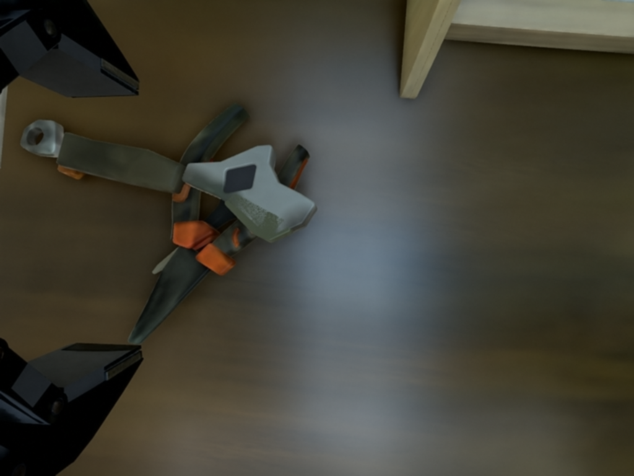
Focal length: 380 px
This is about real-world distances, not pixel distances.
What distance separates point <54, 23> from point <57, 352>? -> 10.5 cm
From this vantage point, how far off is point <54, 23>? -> 10.0 cm
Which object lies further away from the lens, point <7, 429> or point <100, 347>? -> Point <100, 347>
